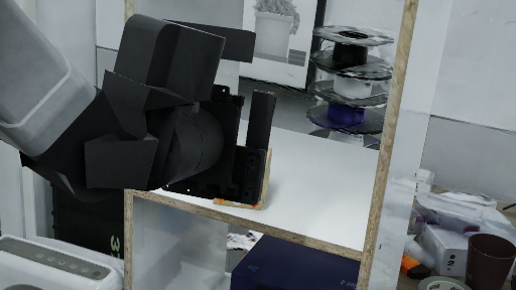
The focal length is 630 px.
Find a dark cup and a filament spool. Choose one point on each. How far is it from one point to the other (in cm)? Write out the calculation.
Dark cup: at (498, 256), depth ≈ 124.2 cm
Filament spool: at (365, 95), depth ≈ 152.0 cm
Difference across the image ≈ 40.0 cm
Depth difference = 152.0 − 124.2 = 27.8 cm
Distance = √(difference across the image² + depth difference²) = √(40.0² + 27.8²) = 48.7 cm
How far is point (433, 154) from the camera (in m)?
1.743
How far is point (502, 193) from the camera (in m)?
1.701
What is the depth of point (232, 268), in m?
2.158
